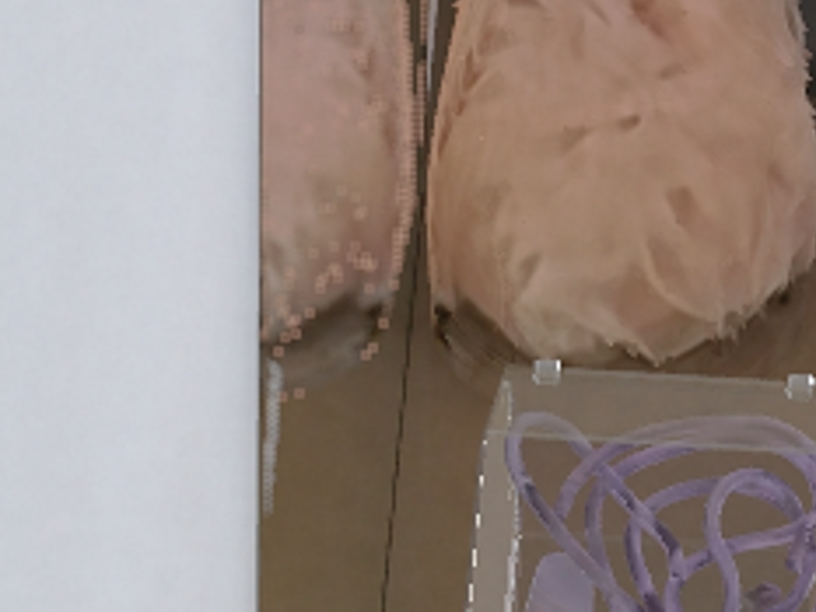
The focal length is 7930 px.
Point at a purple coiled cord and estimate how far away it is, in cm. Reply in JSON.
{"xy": [642, 515], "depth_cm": 278.8}
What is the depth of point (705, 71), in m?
2.910
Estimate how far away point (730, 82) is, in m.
2.909
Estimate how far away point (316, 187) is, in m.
2.209
